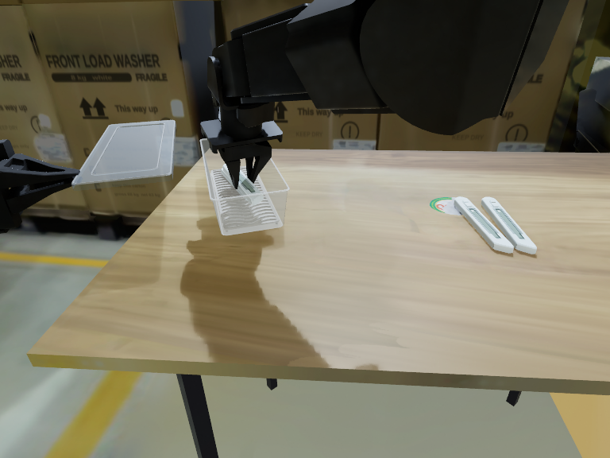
**What's the front-to-back distance from the point at x=338, y=10 to the white utility knife at x=499, y=242, relative to the camera (meters)? A rough figure will do.**
Roughly 0.25 m

**Is it the case that the clear plastic lid at x=138, y=144 is closer to the camera than the point at x=13, y=216? (Y/N)**
N

**Estimate depth: the point at x=382, y=11. Answer in meters. A rough figure will do.**
Roughly 0.23 m

**distance camera the point at x=365, y=36
Answer in meters. A rough figure will do.**
Roughly 0.25 m

**camera to the point at x=28, y=200 distance pls
Answer in meters. A rough figure will do.**
Roughly 0.46 m

**what is distance of the point at x=504, y=101 to the camera
Answer in meters. A rough figure will do.**
Roughly 0.25 m

**Let me know the depth of the point at x=459, y=83. Answer in meters. A rough figure will do.**
Roughly 0.23 m

